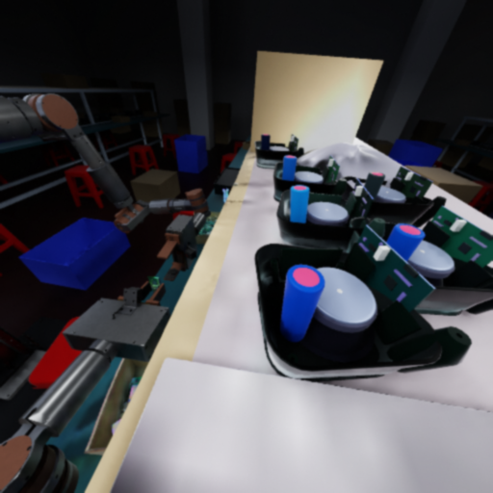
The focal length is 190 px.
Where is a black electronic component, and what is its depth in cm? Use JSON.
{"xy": [269, 161], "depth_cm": 48.9}
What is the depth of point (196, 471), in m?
0.10
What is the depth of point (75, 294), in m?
1.55
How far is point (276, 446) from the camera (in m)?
0.10
